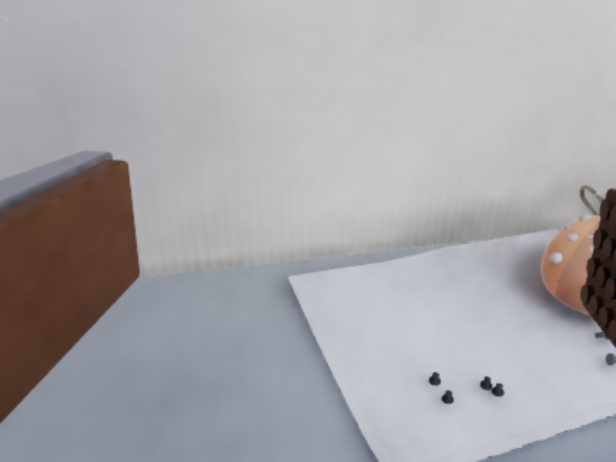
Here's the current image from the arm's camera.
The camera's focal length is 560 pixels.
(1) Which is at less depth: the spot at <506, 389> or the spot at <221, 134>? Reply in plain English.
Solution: The spot at <506, 389>.
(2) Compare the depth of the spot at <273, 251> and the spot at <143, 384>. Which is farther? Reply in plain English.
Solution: I'd go with the spot at <273, 251>.
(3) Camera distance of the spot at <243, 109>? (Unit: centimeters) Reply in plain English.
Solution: About 28.3 cm.
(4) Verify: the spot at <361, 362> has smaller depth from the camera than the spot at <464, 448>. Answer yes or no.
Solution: no
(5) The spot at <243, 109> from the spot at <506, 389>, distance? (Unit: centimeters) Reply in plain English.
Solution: Roughly 18.1 cm in a straight line.
